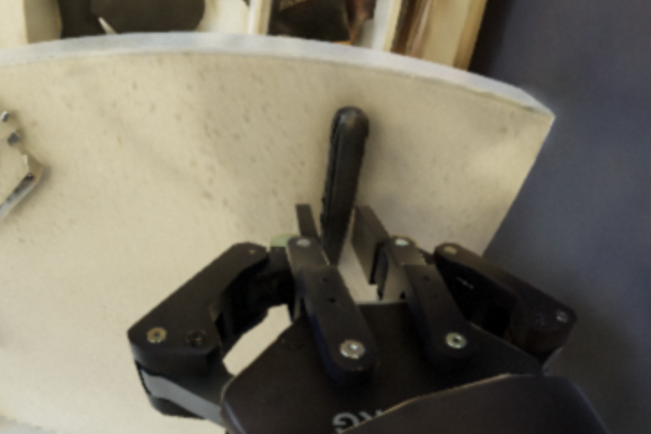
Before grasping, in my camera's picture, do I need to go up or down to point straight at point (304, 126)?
Up.
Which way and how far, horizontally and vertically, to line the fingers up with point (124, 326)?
5.7 in to the left; 4.4 in down.
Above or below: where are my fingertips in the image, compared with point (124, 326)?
Above.
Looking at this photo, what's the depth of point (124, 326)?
10.5 in.
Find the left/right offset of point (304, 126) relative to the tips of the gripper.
0.5 in to the left.
